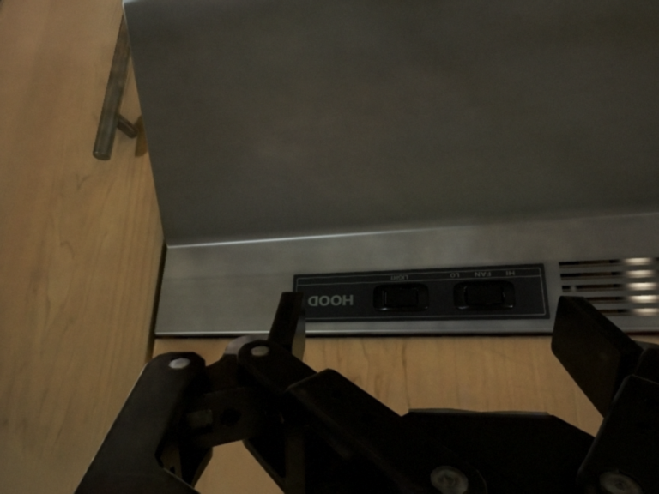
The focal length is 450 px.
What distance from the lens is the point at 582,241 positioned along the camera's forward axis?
0.246m

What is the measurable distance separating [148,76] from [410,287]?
17.7 cm

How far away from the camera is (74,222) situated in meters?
0.357

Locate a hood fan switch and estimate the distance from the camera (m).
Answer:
(492, 297), 0.245 m

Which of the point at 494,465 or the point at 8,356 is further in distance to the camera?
the point at 8,356

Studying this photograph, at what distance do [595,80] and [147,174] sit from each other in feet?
0.984

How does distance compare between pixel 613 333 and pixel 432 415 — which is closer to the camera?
pixel 432 415

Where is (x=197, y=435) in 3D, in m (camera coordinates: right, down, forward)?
(-0.031, 0.045, 0.108)

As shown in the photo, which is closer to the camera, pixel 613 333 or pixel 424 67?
pixel 613 333

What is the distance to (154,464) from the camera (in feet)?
0.254

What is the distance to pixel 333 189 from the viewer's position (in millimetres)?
260

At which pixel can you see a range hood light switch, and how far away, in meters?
(398, 299), 0.259 meters

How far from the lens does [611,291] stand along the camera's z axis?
234 mm

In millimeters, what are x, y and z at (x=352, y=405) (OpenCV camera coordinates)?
(4, 30, 86)

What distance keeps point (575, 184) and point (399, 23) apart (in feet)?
0.407

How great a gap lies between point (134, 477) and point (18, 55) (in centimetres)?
51.5

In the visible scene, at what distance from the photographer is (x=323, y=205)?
0.270 metres

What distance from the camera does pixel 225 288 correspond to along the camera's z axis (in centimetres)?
29.8

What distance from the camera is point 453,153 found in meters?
0.231
